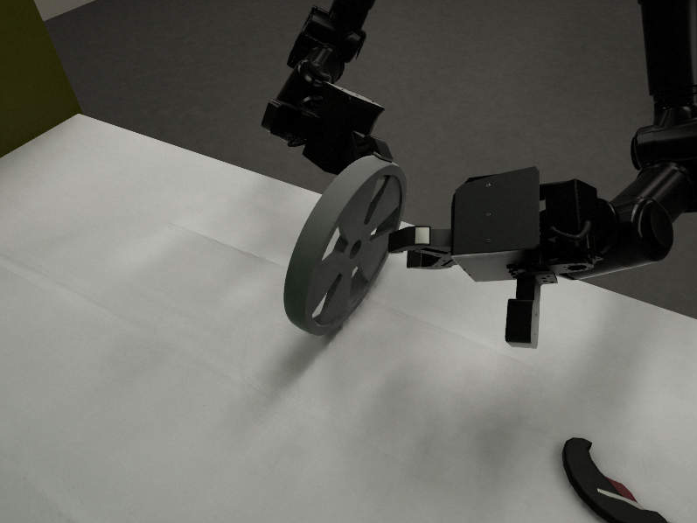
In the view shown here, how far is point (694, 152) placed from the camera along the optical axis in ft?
2.486

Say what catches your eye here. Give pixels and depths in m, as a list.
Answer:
- gray spoked wheel (307, 261): 0.743 m

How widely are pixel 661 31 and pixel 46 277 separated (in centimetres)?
111.7

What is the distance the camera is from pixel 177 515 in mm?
752

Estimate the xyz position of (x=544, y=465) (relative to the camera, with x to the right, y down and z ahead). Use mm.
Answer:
(269, 280, 763)

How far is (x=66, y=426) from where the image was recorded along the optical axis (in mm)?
859

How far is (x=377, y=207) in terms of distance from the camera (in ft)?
2.837

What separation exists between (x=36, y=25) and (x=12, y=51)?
0.084 meters

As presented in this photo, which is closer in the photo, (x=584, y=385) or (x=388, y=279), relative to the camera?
(x=584, y=385)

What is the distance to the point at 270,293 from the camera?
1.023 meters

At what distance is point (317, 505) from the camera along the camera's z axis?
74.8 cm

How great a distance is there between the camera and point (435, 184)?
2394 mm

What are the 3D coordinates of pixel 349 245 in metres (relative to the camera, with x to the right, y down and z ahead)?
(0.002, -0.024, 0.839)

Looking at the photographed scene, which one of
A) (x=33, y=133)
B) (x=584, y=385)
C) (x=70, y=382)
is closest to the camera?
(x=584, y=385)

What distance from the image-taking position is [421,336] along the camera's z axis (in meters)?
0.933

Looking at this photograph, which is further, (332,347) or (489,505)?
(332,347)

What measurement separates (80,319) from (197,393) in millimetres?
282

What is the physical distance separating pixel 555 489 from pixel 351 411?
300 mm
